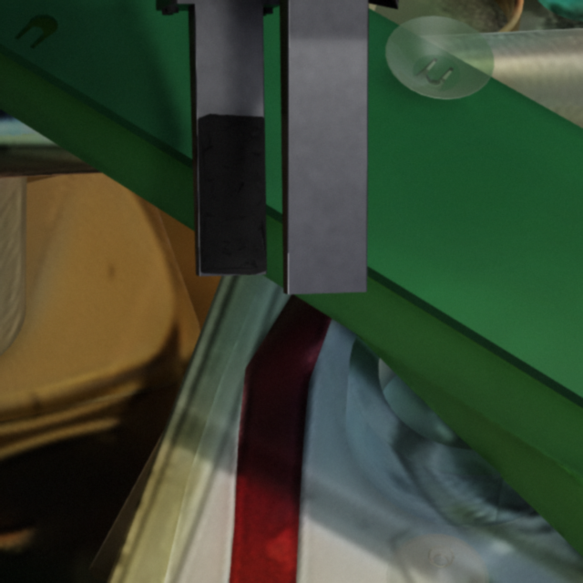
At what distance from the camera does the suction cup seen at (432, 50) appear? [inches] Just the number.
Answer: 30.0
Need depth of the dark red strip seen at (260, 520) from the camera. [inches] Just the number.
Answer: 30.9
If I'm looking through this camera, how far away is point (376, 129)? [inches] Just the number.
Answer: 29.2
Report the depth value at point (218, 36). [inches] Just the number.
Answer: 24.9
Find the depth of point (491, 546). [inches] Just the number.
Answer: 30.8
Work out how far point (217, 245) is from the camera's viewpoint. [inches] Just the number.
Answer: 24.9
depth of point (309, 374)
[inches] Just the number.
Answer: 32.7
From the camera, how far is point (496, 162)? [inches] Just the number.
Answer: 29.0
